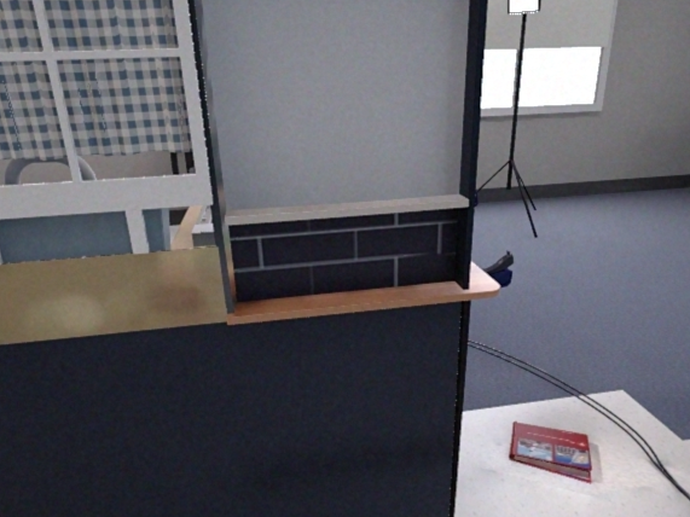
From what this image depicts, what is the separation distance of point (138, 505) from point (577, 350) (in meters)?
1.30

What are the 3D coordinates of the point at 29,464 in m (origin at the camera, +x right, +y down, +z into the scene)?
(-0.443, 0.289, 0.657)

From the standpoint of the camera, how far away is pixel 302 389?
68.9cm

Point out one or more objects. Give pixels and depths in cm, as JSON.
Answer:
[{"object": "red book", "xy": [561, 453], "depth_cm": 105.6}]

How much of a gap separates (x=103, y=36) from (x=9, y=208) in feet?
0.74

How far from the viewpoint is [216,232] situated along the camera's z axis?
58.7cm

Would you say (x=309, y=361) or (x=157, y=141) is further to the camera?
(x=309, y=361)

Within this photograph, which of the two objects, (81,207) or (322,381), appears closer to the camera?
(81,207)

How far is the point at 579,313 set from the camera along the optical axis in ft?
5.62

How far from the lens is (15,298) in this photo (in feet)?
1.88

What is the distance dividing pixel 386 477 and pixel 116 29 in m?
0.74

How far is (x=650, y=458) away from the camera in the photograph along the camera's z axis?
1.06m

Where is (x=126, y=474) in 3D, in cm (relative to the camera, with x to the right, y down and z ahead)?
(-32.1, 31.6, 68.9)

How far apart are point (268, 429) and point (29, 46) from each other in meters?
0.57

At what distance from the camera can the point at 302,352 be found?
2.189 feet

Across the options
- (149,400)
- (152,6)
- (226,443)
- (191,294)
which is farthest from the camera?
(226,443)

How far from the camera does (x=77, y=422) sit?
64.6 cm

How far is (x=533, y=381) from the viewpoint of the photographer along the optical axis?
1344 mm
